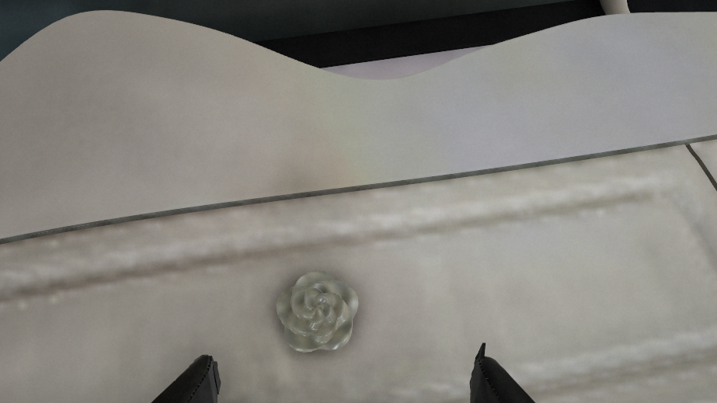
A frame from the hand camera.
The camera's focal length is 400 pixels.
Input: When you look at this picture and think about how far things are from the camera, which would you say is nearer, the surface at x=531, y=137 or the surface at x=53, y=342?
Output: Between the surface at x=531, y=137 and the surface at x=53, y=342, the one more in the foreground is the surface at x=53, y=342.
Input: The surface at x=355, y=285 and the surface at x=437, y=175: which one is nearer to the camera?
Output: Of the surface at x=355, y=285 and the surface at x=437, y=175, the shallower in depth is the surface at x=355, y=285.
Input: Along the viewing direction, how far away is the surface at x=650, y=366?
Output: The camera sees the surface at x=650, y=366 at a depth of 16.6 centimeters.
